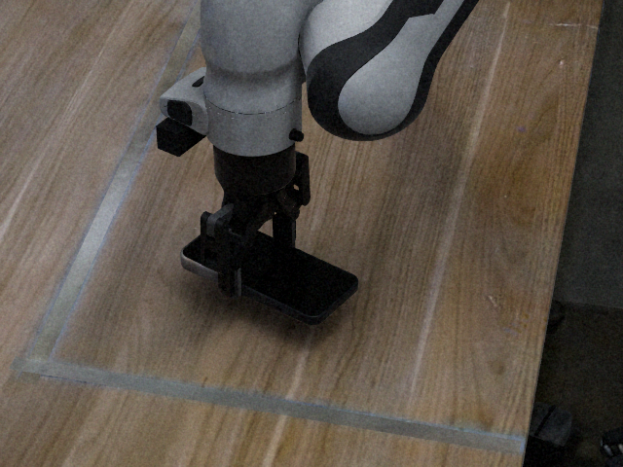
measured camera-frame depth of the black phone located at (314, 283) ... 175 cm.
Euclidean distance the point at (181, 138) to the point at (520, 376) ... 38 cm.
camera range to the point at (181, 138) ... 169 cm.
